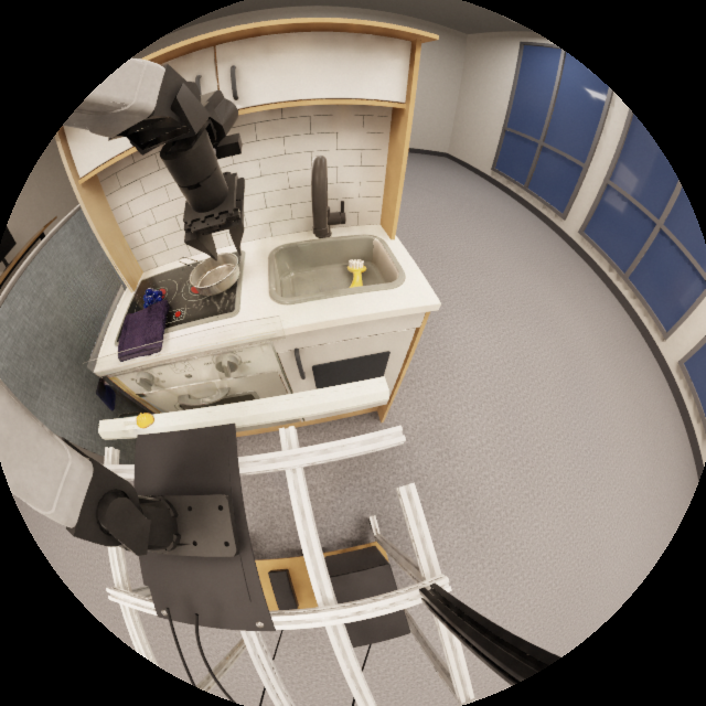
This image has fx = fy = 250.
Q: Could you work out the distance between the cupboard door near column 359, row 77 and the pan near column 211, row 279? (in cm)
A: 44.3
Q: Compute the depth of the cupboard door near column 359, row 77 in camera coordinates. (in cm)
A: 22.6
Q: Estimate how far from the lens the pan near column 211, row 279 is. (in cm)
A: 42.0
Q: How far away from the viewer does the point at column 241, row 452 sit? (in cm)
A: 84.6
